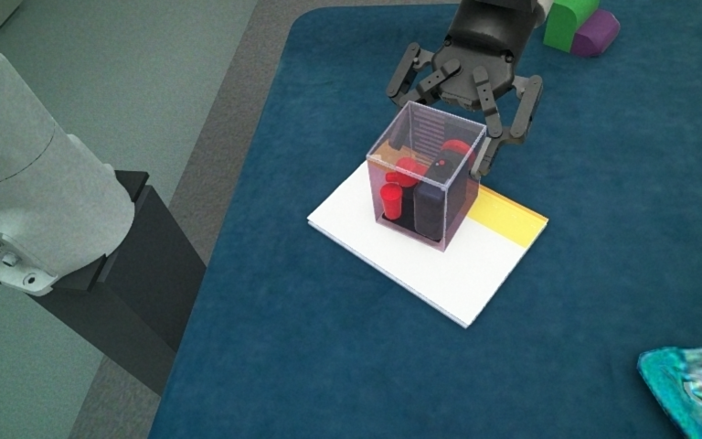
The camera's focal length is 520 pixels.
Find the distance between the purple toy brick at (597,36) and the spot at pixel (517,233). Give it in inches. Answer in JSON.
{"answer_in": 12.7}
closer one? the spot at pixel (120,342) / the clear box at (427,200)
Answer in JSON.
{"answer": "clear box at (427,200)"}
how far away is the purple toy brick at (597,36) from the camera in this shot
Give it in inches. Answer in JSON.
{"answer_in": 26.5}
Which of the two, the spot at pixel (153,199) or the spot at pixel (32,288), is further from the camera? Answer in JSON.
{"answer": "spot at pixel (153,199)"}
Measure how far the clear box at (427,200) and the spot at pixel (32,288) are from each other. Give it in inches. Answer in JSON.
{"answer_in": 17.3}
Is the spot at pixel (600,12) at a shallower depth than the spot at pixel (517,233)? Answer in JSON.
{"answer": false}
Is the spot at pixel (20,104) or the spot at pixel (509,207) the nearer one? Answer in JSON.
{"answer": "spot at pixel (20,104)"}
Please estimate how far the spot at pixel (600,12) lies from the spot at pixel (509,207). Give it in inches. Answer in JSON.
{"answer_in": 13.6}
